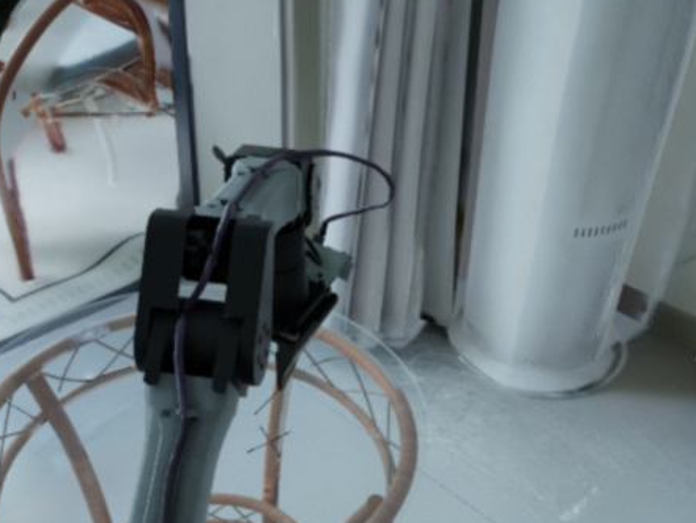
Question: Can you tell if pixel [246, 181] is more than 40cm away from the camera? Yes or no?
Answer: Yes

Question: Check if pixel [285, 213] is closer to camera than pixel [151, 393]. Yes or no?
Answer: No

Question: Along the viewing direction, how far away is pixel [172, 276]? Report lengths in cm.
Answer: Around 67.6cm

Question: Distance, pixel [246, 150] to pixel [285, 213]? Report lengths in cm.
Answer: Around 8.3cm

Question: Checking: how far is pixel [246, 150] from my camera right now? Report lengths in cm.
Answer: Around 87.6cm

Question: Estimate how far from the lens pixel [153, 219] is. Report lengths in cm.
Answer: Around 68.3cm

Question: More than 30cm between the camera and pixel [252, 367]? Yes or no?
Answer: Yes

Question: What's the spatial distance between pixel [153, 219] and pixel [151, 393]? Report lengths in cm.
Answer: Around 12.8cm

